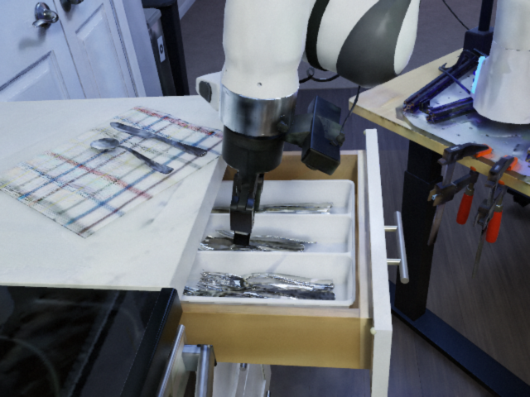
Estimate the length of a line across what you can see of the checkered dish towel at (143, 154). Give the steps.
Actual size ≈ 28.8 cm
Endpoints: (34, 209), (202, 125)
Size in pixels = √((202 - 34)² + (209 - 125)²) = 188 px
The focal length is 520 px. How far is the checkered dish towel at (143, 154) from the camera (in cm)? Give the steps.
Depth = focal length × actual size / size in pixels = 520 × 28.8 / 188 = 79.7 cm
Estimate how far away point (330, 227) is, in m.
0.84
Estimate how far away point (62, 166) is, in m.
0.80
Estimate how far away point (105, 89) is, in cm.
180.4
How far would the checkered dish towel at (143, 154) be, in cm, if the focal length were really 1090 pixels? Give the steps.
Depth = focal length × actual size / size in pixels = 1090 × 28.8 / 188 = 167.0 cm
